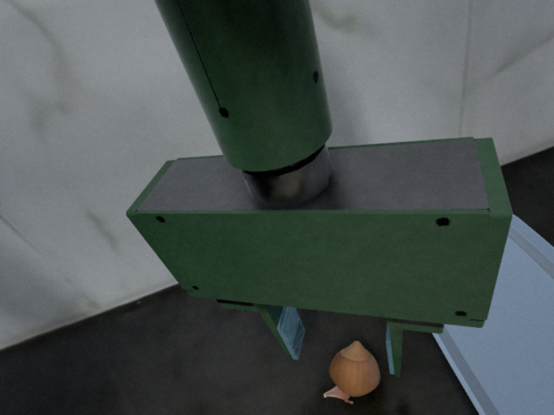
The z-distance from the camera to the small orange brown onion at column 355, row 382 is 25.0 cm.
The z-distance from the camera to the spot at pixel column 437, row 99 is 34.1 cm.
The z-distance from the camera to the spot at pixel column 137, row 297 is 41.1 cm.
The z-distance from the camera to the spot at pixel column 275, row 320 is 22.5 cm.
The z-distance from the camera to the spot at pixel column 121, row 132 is 29.0 cm.
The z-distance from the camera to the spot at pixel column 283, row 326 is 22.9 cm.
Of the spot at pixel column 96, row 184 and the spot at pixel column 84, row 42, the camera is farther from the spot at pixel column 96, row 184.
